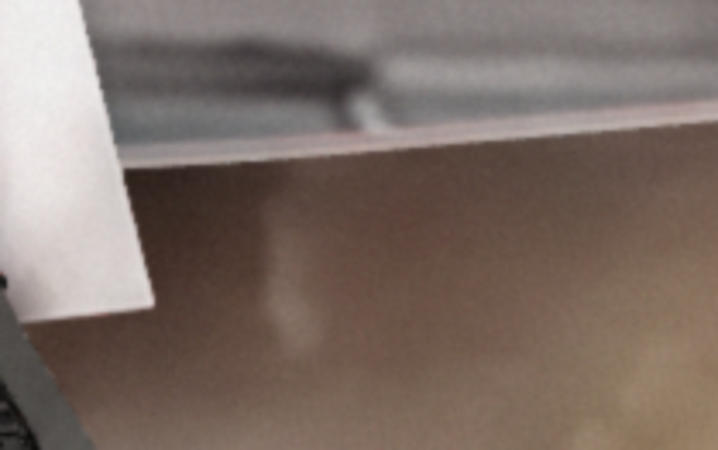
I want to know how far point (183, 97) is from the camera.
Answer: It's roughly 40 centimeters from the lens.
Is point (472, 286) more than 52 centimeters from where the picture was taken? Yes or no?
Answer: yes
Work out how far point (166, 87) is from point (455, 12).
Answer: Just about 8 centimeters.
Along the viewing direction, how far away is point (166, 87)?
Answer: Close to 40 centimeters.
Point (616, 187) farther than point (455, 12) by?
Answer: by 44 centimeters
What's the depth to point (651, 245)?
Answer: Roughly 86 centimeters.
Need depth of point (359, 42) from the camera.
Answer: The camera is 41 centimeters from point (359, 42).
